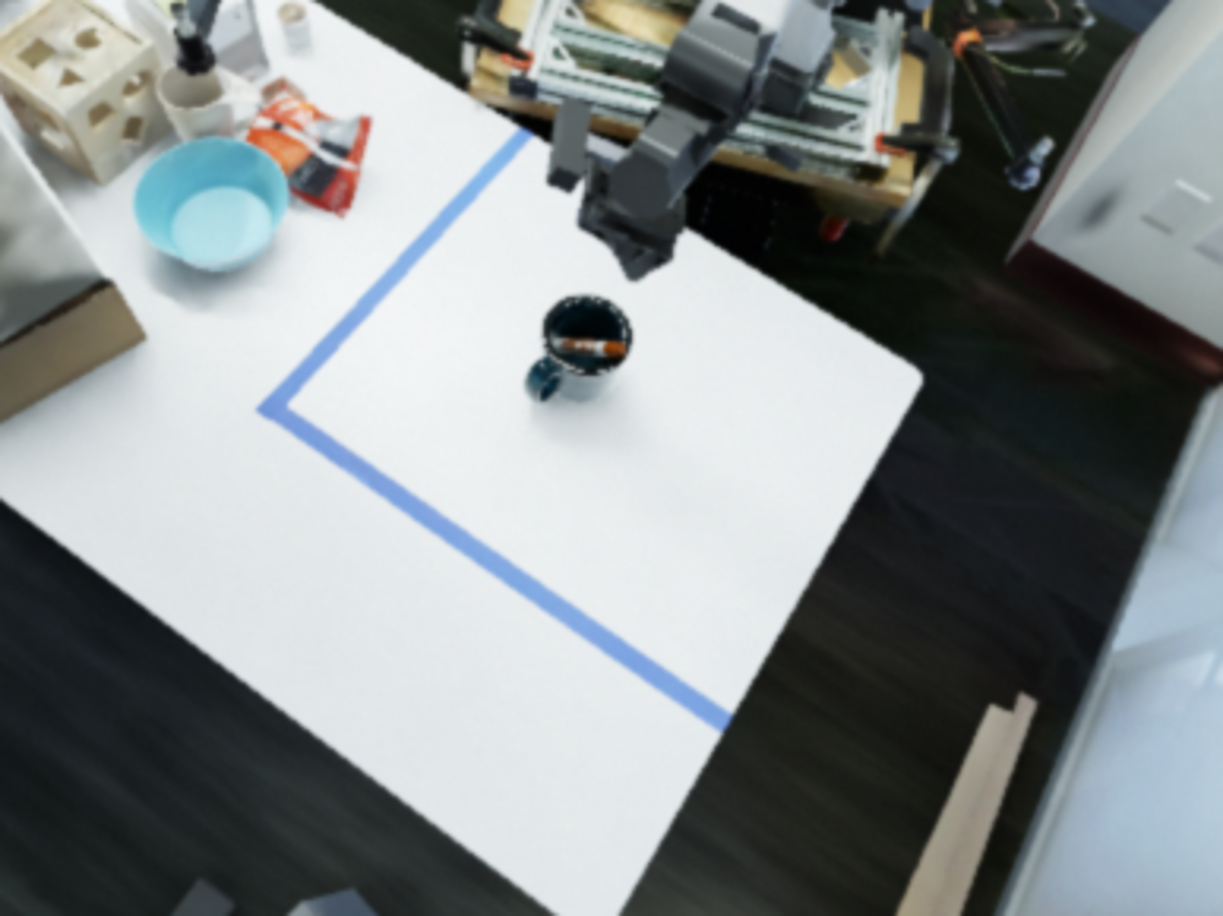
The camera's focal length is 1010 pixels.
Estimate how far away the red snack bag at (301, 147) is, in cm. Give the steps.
Actual size ≈ 14.1 cm
Edges: (249, 129), (360, 168)
Apparent size = √((360 − 249)² + (168 − 129)²) = 118 px
Depth = focal length × actual size ÷ apparent size = 1010 × 14.1 ÷ 118 = 120.7 cm
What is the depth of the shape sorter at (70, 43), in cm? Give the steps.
Actual size ≈ 11.5 cm
Edges: (26, 78), (102, 19)
Apparent size = √((102 − 26)² + (78 − 19)²) = 96 px
Depth = focal length × actual size ÷ apparent size = 1010 × 11.5 ÷ 96 = 121.0 cm
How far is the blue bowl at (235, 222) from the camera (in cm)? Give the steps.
Actual size ≈ 16.2 cm
Edges: (183, 259), (238, 139)
Apparent size = √((238 − 183)² + (259 − 139)²) = 132 px
Depth = focal length × actual size ÷ apparent size = 1010 × 16.2 ÷ 132 = 124.0 cm
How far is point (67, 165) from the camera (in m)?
1.274
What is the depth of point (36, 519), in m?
1.086
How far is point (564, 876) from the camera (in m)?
0.993
